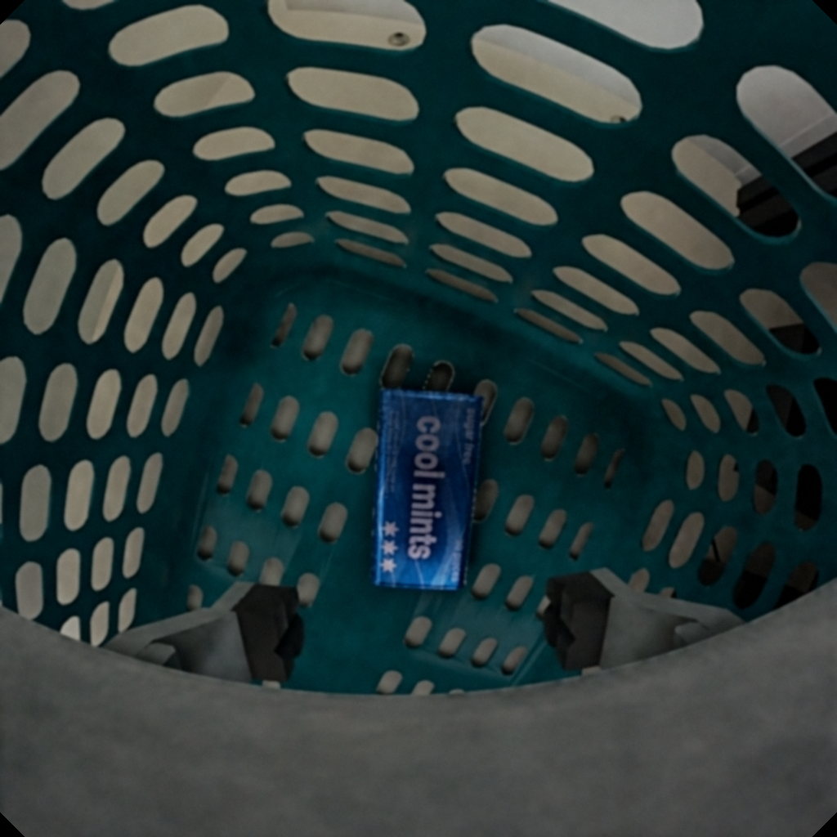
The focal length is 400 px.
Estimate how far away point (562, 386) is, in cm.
16.1
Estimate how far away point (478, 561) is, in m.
0.167
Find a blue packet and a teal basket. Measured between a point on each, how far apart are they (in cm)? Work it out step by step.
Blue packet: at (408, 443), depth ≈ 14.5 cm
Teal basket: at (646, 477), depth ≈ 15.8 cm
Difference in the image plane ≈ 10.8 cm
Depth difference = 15.8 - 14.5 = 1.3 cm
Distance = √(difference in the image plane² + depth difference²) = √(10.8² + 1.3²) = 10.9 cm
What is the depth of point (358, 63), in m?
0.047
